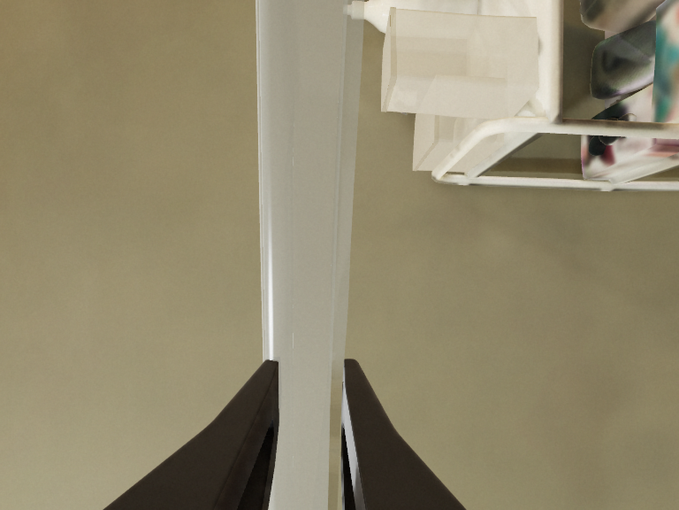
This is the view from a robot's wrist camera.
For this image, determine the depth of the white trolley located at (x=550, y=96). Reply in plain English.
58.5 centimetres, roughly.
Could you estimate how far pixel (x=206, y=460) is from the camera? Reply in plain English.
Roughly 6.7 centimetres.
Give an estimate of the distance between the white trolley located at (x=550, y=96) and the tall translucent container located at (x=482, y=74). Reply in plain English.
About 9.3 centimetres apart.
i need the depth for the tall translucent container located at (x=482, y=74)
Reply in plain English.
That's 61.1 centimetres.
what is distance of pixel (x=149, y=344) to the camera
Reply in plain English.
94.3 centimetres or so.
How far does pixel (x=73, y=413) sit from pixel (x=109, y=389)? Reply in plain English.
It comes to 8.8 centimetres.
